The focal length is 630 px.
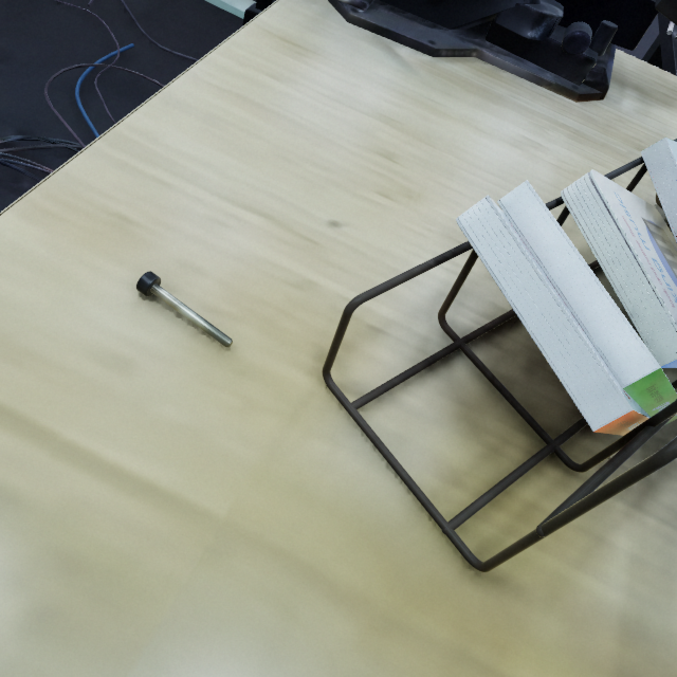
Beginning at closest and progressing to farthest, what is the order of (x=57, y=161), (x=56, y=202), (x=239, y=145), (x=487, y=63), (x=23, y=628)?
(x=23, y=628), (x=56, y=202), (x=239, y=145), (x=487, y=63), (x=57, y=161)

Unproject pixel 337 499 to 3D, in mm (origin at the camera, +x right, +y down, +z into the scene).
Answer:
(0, 59, 231)

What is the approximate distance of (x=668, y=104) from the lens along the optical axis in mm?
487

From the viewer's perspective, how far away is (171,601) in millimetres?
198

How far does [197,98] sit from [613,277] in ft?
0.781

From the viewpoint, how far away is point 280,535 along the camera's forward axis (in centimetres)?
21.8

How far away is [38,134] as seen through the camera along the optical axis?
1.377m

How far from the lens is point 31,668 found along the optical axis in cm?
17.9

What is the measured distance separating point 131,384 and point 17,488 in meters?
0.052

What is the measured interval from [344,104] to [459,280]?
170mm

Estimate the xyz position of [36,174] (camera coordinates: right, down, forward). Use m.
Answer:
(-0.626, -0.341, 1.309)

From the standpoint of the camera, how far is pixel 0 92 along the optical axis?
1428 mm

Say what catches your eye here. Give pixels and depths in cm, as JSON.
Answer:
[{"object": "dark wire basket", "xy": [584, 494], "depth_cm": 19.8}, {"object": "long bolt", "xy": [146, 284], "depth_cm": 25.6}]

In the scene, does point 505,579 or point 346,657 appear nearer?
point 346,657

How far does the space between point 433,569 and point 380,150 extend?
0.773 feet

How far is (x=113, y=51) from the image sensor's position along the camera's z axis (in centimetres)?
161.9

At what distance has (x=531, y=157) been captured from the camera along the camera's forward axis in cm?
39.7

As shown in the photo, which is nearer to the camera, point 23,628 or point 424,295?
point 23,628
